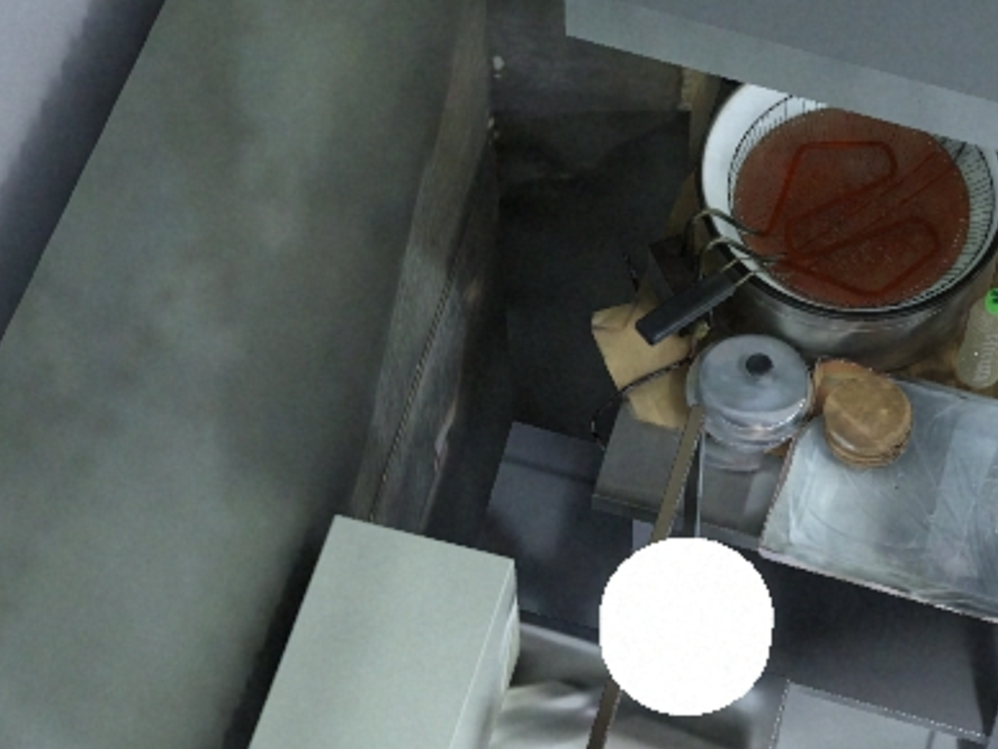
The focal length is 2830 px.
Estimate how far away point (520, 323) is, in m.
4.43
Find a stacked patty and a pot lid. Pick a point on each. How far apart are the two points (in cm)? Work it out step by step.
Stacked patty: pixel (860, 402), depth ≈ 370.0 cm
Pot lid: pixel (754, 402), depth ≈ 368.0 cm
Gap across the image ≈ 13.7 cm
Depth gap = 370.0 - 368.0 = 2.0 cm
Straight-line distance = sqrt(gap across the image^2 + depth gap^2) = sqrt(13.7^2 + 2.0^2) = 13.8 cm
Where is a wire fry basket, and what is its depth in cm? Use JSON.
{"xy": [693, 297], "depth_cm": 361.0}
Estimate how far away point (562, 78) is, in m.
3.80
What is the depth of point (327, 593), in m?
3.28
